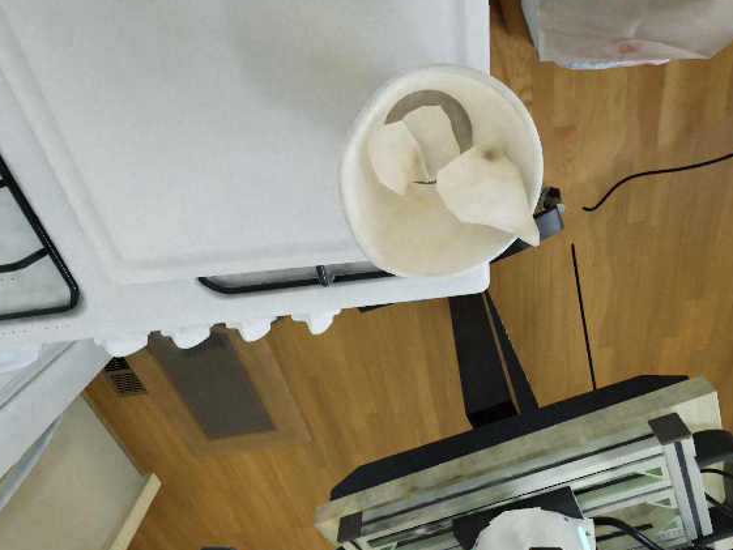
Prompt: How far should you strafe to line up with point 329,209?
Response: left by 53mm

Prompt: Across and up/down, how far is point 373,63 from where the TCP is pointing?
Response: left by 19mm / up by 101mm

Prompt: How far must you still advance to be level with point 329,209?
Response: ~231mm

Prompt: State the lateral offset of point 51,301 with respect to the gripper tips.
Response: left by 322mm

Prompt: For this image, determine the depth of point 373,63.
Response: ~262mm

Prompt: How far is point 51,301 in front of your fingers, counting only the direction they point?
Response: ~281mm

